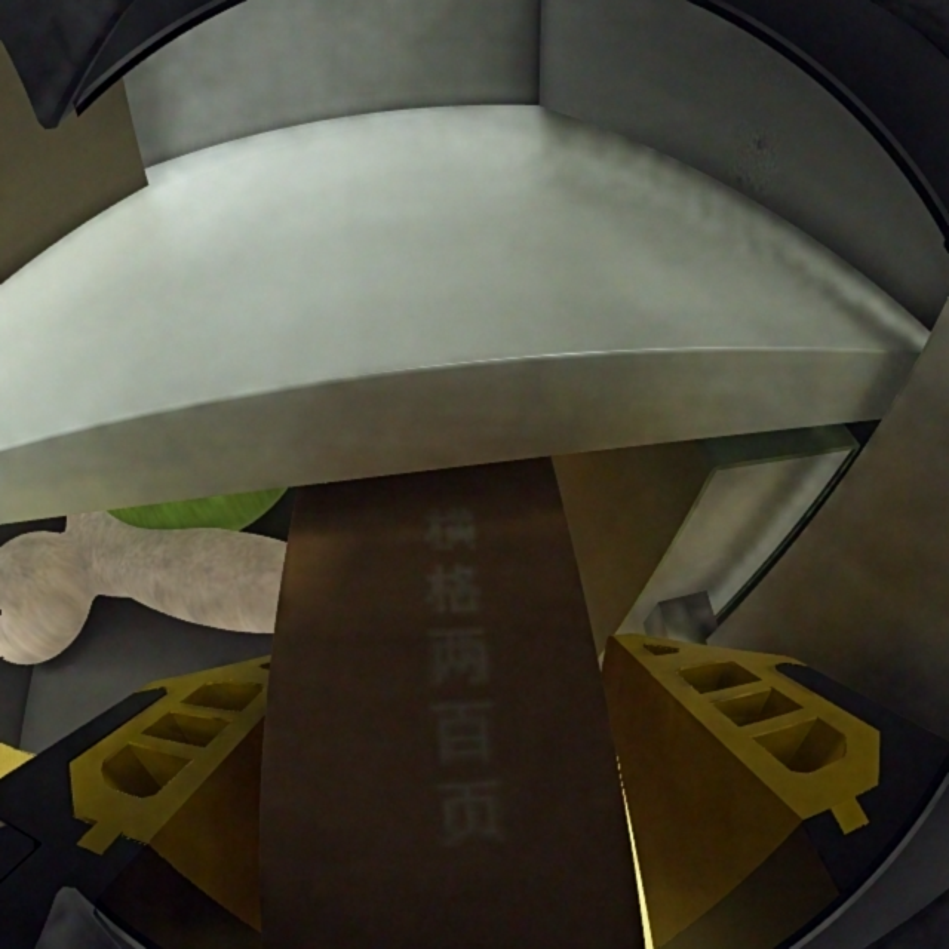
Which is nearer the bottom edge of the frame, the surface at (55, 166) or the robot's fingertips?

the robot's fingertips

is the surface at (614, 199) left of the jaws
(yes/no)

no

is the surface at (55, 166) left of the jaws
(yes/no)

yes

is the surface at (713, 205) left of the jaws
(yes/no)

no

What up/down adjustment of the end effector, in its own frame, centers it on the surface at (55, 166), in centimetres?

up by 13.7 centimetres

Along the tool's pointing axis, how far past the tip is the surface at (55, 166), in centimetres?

~6.8 centimetres

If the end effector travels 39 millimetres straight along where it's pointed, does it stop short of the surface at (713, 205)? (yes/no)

no

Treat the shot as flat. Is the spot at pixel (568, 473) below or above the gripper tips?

above

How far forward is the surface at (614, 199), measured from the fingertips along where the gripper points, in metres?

~0.024 metres

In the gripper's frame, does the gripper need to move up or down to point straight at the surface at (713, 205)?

up

